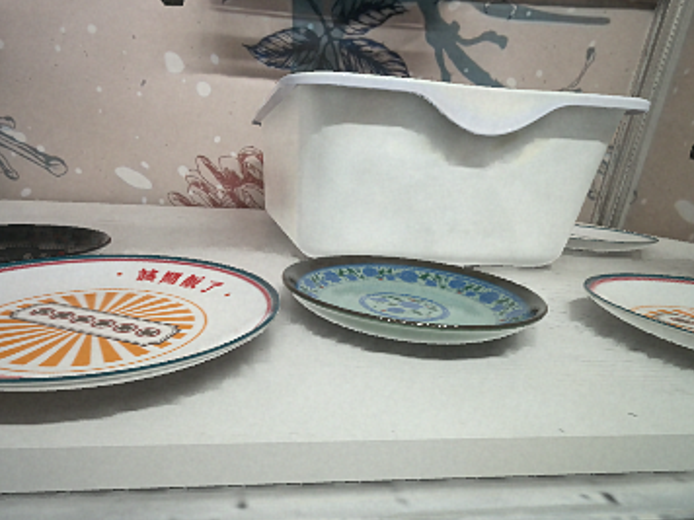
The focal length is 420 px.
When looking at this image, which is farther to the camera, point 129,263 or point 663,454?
point 129,263

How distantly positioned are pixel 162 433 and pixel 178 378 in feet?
0.12

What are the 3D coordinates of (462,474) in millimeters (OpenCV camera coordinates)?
(38, 77, 146)

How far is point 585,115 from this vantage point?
1.310 ft

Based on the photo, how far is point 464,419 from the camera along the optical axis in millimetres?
155

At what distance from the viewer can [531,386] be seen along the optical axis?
18.9 centimetres

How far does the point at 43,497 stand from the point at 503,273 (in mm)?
385

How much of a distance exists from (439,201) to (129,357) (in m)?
0.29

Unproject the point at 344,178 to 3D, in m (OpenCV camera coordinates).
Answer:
(-0.009, -0.061, 0.355)

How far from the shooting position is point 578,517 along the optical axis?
0.460ft

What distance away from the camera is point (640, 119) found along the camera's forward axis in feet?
3.07

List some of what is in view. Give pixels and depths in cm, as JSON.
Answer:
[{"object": "black plate", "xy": [41, 240], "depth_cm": 33.9}, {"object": "white plate", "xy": [65, 343], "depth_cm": 16.0}, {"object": "white plastic bin", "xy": [500, 174], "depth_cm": 39.3}, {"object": "blue patterned plate", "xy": [420, 298], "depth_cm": 29.0}]

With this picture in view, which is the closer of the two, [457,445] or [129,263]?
[457,445]

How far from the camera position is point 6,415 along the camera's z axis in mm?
116

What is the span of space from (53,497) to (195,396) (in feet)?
0.18

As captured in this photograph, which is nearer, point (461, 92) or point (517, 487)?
point (517, 487)

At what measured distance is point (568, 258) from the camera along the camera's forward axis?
0.53 metres

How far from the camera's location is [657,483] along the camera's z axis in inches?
6.47
